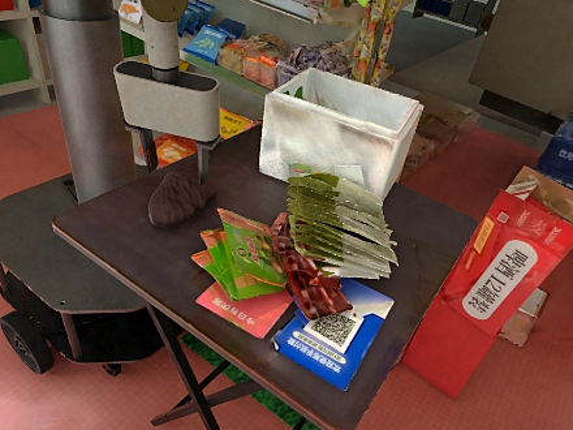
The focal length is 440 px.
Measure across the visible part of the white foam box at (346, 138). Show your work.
True size ~ 30.2 cm
Edges: (264, 113), (404, 157)
Size in the image = sqrt((404 - 264)**2 + (157 - 113)**2) = 147 px
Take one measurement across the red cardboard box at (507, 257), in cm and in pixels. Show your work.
True size ~ 43.1 cm
Edges: (464, 316), (562, 185)
Size in the image = sqrt((562 - 464)**2 + (316 - 185)**2) = 164 px
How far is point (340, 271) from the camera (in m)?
0.687
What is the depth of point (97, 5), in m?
0.884
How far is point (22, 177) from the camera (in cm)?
198.7
